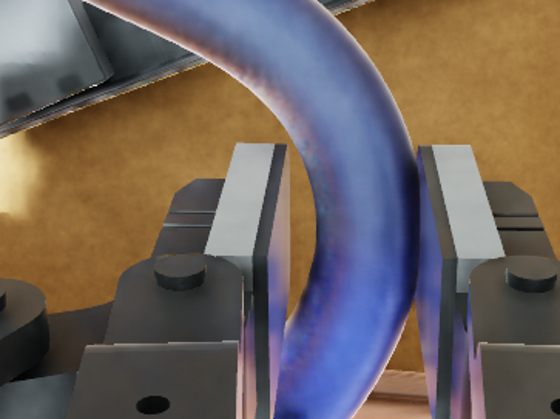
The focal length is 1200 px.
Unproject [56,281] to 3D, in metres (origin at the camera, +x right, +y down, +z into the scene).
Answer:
(-0.069, 0.022, 0.375)

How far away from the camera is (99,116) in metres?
0.364

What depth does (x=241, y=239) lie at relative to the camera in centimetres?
12.7

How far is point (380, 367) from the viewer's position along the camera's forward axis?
0.155 m

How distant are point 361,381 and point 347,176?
2.7cm

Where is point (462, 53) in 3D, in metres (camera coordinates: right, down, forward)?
(0.056, -0.048, 0.364)

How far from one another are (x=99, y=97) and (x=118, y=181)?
0.049m

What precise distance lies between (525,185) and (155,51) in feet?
0.405

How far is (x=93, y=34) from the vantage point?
332mm

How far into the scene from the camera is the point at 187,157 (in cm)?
36.8

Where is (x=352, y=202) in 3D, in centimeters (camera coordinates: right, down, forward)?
(0.9, -0.1, 14.9)

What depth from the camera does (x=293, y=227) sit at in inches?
14.72

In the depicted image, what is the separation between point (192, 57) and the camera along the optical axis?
0.335 meters

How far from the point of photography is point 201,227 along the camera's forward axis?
0.141m

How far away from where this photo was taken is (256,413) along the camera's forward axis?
5.17 inches
